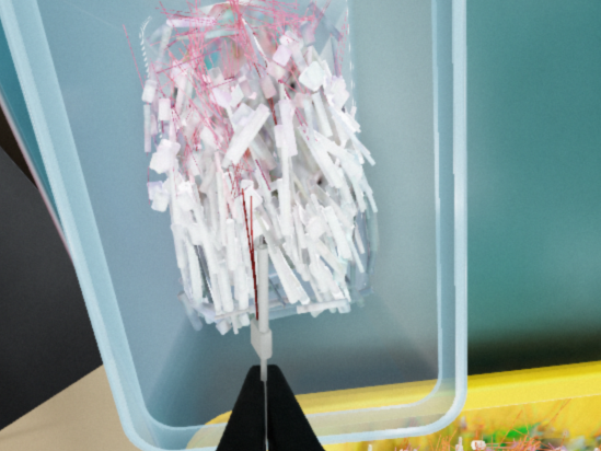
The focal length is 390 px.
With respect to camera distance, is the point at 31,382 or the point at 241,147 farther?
the point at 31,382

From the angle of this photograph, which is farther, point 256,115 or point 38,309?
point 38,309

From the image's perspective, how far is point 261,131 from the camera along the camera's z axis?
0.159m

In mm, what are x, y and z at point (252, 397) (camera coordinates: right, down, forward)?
(-11, 35, 85)

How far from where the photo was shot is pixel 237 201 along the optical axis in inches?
6.07

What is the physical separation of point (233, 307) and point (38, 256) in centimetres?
67.3

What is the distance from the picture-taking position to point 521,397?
0.614 ft

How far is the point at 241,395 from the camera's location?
3.38 inches

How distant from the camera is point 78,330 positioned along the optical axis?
0.737 metres

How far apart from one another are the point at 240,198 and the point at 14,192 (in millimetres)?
679

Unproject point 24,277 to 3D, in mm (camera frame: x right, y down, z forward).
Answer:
(-518, 91, 686)

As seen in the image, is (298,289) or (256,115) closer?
(256,115)

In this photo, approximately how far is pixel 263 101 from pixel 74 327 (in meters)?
0.758

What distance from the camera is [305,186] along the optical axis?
6.71 inches

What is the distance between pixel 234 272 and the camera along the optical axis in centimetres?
17.1

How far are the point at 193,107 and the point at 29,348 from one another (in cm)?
82.7

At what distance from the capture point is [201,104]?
0.136m
